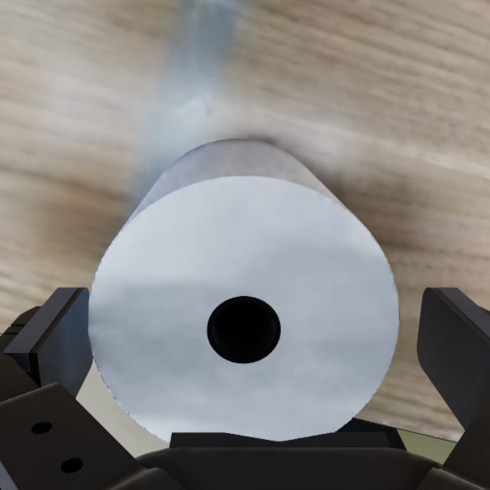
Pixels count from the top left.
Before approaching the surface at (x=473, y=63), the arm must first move 3 in right and 3 in up.
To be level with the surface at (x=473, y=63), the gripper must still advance 2 in.
